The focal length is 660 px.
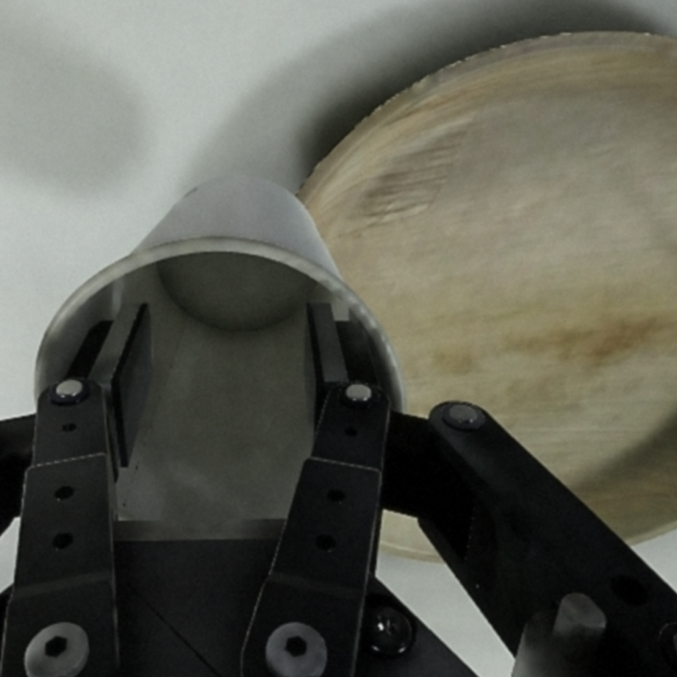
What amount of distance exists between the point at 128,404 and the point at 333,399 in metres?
0.046

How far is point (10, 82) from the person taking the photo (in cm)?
22.6

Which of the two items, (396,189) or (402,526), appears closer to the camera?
(396,189)

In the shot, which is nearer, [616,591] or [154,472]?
[616,591]

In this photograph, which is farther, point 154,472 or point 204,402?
point 204,402

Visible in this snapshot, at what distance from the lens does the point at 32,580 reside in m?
0.082

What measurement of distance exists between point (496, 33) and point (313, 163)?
0.083m

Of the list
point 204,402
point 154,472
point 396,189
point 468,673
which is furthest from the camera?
point 396,189

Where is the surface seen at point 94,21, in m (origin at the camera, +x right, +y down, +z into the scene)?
(-0.088, -0.115, 0.220)

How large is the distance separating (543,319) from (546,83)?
4.14 inches

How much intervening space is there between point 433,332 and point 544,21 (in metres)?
0.133

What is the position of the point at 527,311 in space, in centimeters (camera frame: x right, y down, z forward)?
(8.2, -1.3, 30.4)

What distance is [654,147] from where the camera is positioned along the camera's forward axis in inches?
10.60

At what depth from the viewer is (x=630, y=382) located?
12.93 inches

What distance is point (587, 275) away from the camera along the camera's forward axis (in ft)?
0.977

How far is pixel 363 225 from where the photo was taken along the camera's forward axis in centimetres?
27.0

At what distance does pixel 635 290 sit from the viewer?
0.303 metres

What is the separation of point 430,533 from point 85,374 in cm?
7.6

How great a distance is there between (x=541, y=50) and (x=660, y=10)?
5.9cm

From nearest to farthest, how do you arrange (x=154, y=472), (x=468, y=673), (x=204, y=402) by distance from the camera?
(x=468, y=673) < (x=154, y=472) < (x=204, y=402)

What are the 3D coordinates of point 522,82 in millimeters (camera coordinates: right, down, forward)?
(68, -95, 244)

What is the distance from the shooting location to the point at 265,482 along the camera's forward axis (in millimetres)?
173

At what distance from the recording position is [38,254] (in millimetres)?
262
